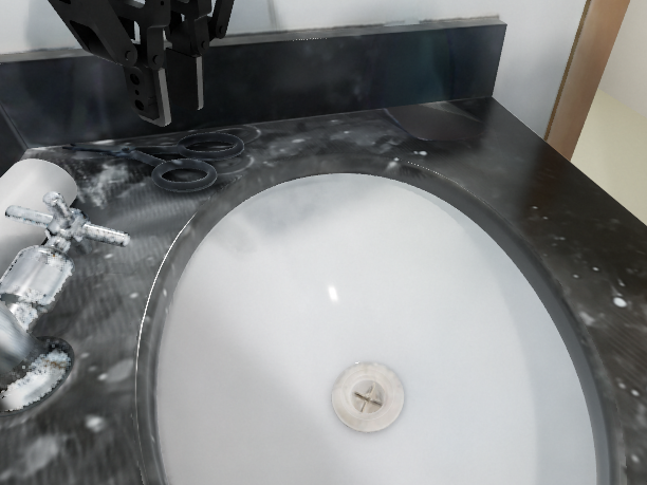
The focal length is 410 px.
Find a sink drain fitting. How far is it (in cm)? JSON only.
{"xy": [367, 408], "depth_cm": 36.9}
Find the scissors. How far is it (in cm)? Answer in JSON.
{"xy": [170, 186], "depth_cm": 31.1}
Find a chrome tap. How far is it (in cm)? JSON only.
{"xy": [45, 361], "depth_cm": 19.6}
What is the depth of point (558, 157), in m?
0.361
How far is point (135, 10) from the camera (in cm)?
21.4
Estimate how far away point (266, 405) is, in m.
0.294
